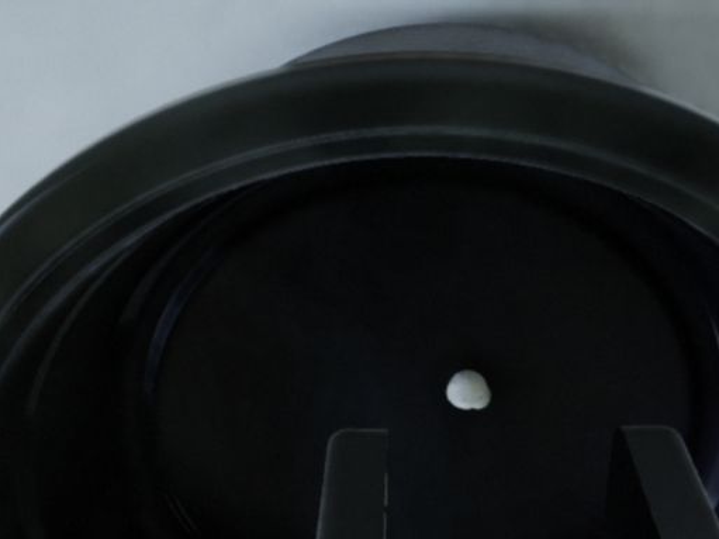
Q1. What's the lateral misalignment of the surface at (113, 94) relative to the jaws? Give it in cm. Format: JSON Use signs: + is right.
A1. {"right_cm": -7.7}

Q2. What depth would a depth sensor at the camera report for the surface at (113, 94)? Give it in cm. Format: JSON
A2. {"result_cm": 23.4}

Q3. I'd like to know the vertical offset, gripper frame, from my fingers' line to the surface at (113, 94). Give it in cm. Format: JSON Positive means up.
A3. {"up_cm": 0.5}

